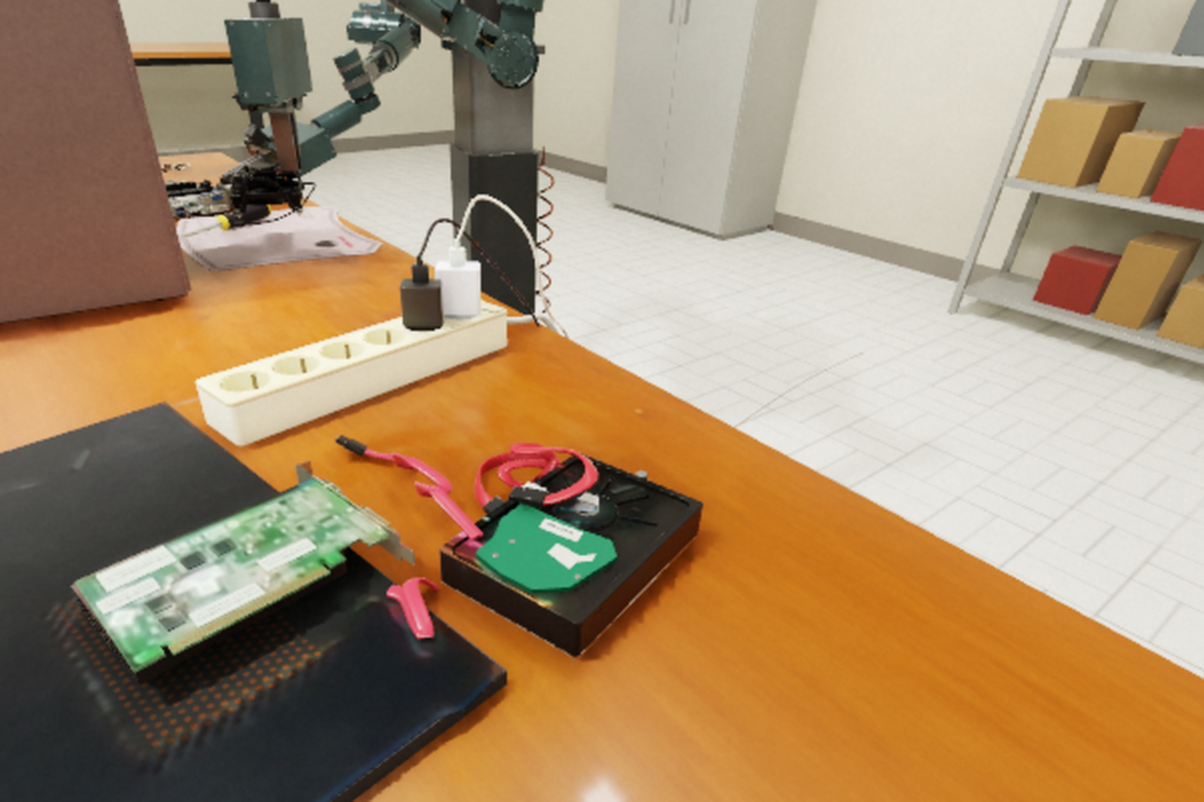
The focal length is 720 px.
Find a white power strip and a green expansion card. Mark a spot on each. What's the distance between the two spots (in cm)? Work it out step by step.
White power strip: at (249, 408), depth ≈ 55.0 cm
Green expansion card: at (131, 598), depth ≈ 37.0 cm
Difference in the image plane ≈ 12.3 cm
Depth difference = 55.0 - 37.0 = 18.0 cm
Total distance = √(difference in the image plane² + depth difference²) = √(12.3² + 18.0²) = 21.8 cm
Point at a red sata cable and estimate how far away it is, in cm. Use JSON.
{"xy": [435, 490], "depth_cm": 44.5}
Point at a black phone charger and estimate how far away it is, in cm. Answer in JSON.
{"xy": [429, 305], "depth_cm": 65.5}
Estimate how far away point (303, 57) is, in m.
0.936
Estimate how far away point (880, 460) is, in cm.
204.9
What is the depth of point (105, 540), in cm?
44.4
